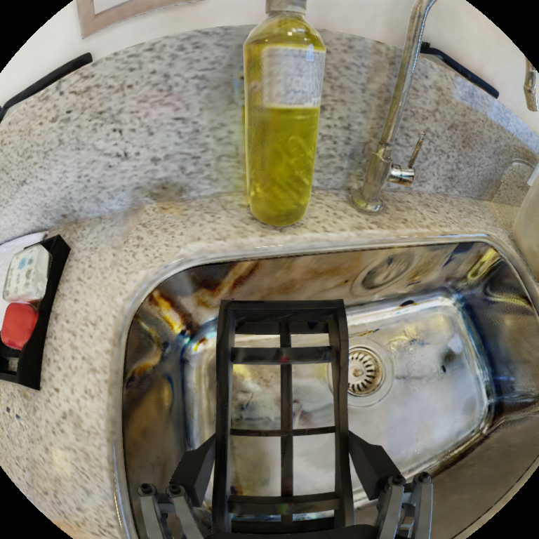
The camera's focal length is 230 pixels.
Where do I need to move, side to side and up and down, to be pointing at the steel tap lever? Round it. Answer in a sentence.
To aim the arm at the steel tap lever, jog it 13 centimetres to the right and 22 centimetres up.
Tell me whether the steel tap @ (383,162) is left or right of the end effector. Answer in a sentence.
The lateral correction needed for the steel tap @ (383,162) is to the right.
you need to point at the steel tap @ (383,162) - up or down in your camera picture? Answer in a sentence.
To be aimed dead at the steel tap @ (383,162), I should move in my camera view up.
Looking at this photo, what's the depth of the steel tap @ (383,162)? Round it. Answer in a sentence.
The image puts the steel tap @ (383,162) at a depth of 20 centimetres.
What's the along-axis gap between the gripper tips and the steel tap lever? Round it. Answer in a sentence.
Along where the gripper points, the separation between its tips and the steel tap lever is 6 centimetres.
